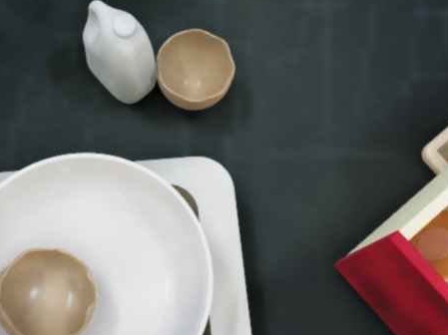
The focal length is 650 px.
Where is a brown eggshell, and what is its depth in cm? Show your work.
Pixel: (193, 78)
Edges: (182, 32), (207, 107)
Size in pixels = sqrt((207 - 182)^2 + (107 - 32)^2) = 79 px
Actual size ≈ 4.3 cm
Distance from the camera = focal length * actual size / size in pixels = 650 * 4.3 / 79 = 35.4 cm
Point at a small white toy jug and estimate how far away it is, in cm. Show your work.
Pixel: (123, 74)
Edges: (87, 17), (152, 88)
Size in pixels = sqrt((152 - 87)^2 + (88 - 17)^2) = 96 px
Actual size ≈ 5.1 cm
Distance from the camera = focal length * actual size / size in pixels = 650 * 5.1 / 96 = 34.5 cm
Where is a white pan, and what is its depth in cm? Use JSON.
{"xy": [86, 204], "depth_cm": 32.2}
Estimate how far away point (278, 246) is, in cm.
36.0
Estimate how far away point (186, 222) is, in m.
0.305
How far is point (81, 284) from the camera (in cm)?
30.8
